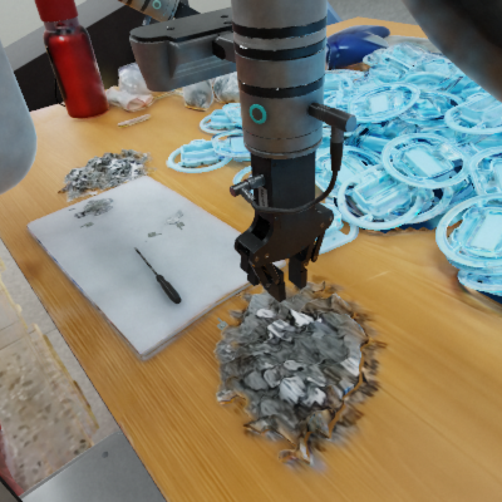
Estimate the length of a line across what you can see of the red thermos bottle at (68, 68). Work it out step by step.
Actual size ≈ 8.3 cm
Endpoints: (54, 73), (96, 61)
Size in pixels = √((96 − 54)² + (73 − 61)²) = 44 px
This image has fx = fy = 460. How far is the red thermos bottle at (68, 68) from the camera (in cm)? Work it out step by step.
Depth = focal length × actual size ÷ size in pixels = 460 × 8.3 ÷ 44 = 86.8 cm
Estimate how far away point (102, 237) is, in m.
0.580
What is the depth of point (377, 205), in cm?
54.9
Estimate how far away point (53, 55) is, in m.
0.862
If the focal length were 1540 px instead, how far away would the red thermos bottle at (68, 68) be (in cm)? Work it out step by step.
Depth = focal length × actual size ÷ size in pixels = 1540 × 8.3 ÷ 44 = 290.5 cm
